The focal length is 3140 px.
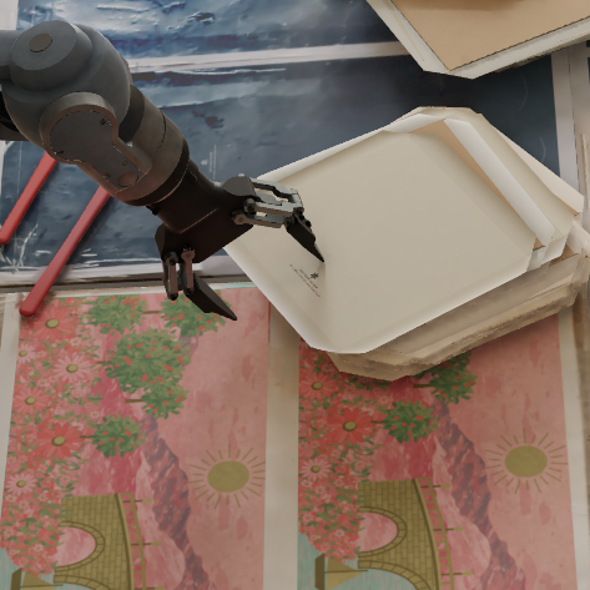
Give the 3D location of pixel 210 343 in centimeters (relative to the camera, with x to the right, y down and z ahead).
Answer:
(-7.0, 4.0, 257.9)

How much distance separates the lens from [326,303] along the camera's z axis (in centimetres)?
252.1

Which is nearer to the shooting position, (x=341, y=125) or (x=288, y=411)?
(x=288, y=411)

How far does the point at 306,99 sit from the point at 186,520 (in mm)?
496

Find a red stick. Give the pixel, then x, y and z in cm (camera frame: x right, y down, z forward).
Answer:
[102, 196], at (-16.5, -8.5, 270.6)

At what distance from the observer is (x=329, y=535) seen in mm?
2420

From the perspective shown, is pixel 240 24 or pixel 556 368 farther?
pixel 240 24

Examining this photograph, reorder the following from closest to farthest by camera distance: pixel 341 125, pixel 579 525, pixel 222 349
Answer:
1. pixel 579 525
2. pixel 222 349
3. pixel 341 125

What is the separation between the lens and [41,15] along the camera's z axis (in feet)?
9.514

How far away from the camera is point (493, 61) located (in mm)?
2741

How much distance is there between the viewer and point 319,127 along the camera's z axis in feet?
9.038

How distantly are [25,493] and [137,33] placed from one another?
56.0 centimetres

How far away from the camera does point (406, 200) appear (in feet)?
8.520

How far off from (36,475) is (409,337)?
0.316 m

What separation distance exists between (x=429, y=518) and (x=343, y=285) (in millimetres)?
221

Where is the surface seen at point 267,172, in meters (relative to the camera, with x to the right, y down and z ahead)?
(-0.024, -0.106, 2.719)

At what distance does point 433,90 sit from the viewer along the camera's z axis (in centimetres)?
277.6

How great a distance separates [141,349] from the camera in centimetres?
258.1
